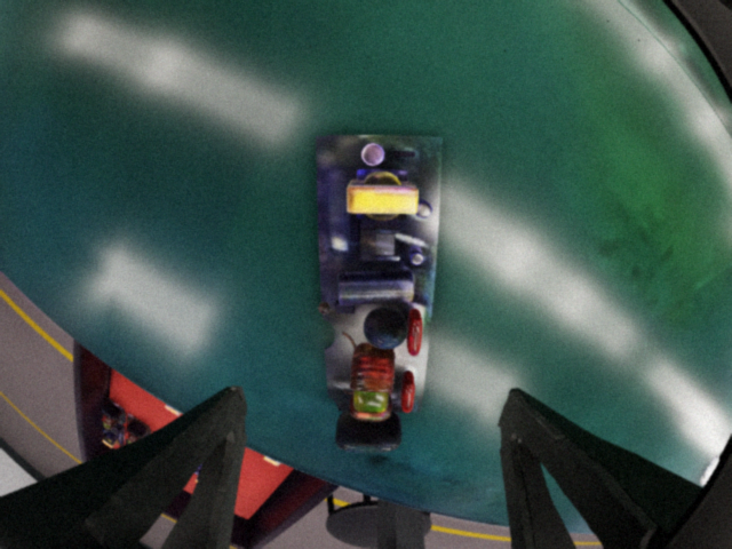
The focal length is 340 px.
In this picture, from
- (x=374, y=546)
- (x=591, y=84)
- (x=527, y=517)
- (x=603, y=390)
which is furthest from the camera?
(x=374, y=546)

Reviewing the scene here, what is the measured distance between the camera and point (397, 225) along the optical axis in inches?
6.18

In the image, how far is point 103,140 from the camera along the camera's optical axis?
0.527ft

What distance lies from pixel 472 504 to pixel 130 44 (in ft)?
1.51

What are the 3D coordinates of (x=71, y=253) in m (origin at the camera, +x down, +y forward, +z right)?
(-0.016, 0.190, -0.219)

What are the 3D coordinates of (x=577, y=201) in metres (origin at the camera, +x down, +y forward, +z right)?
(-0.042, 0.168, 0.121)

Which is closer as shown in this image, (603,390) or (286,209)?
(286,209)

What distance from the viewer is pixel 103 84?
147mm

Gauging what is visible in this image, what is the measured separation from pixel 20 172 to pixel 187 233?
0.18 m

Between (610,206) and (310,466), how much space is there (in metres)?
0.29

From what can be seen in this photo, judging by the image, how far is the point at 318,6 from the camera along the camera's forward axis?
0.14 meters

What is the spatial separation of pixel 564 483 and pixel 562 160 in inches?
6.45

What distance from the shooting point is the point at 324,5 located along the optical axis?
0.14 m

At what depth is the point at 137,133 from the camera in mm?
160

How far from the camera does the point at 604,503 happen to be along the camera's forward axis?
4.1 cm

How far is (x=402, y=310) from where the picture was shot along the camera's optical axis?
190 millimetres

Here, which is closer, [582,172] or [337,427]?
[582,172]
